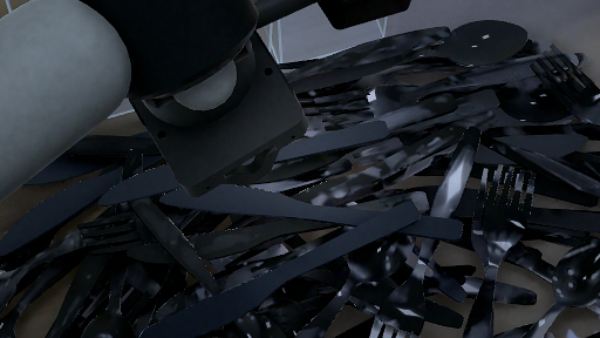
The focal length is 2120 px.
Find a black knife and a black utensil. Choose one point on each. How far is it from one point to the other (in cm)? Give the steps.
Black knife: at (195, 326), depth ≈ 115.2 cm
Black utensil: at (436, 317), depth ≈ 117.7 cm
Difference across the image ≈ 13.3 cm
Depth difference = 117.7 - 115.2 = 2.5 cm
Total distance = sqrt(difference across the image^2 + depth difference^2) = sqrt(13.3^2 + 2.5^2) = 13.5 cm
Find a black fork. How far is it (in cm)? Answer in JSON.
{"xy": [588, 113], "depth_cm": 125.3}
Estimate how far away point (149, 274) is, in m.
1.19
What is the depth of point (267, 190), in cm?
119.7
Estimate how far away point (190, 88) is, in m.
0.82
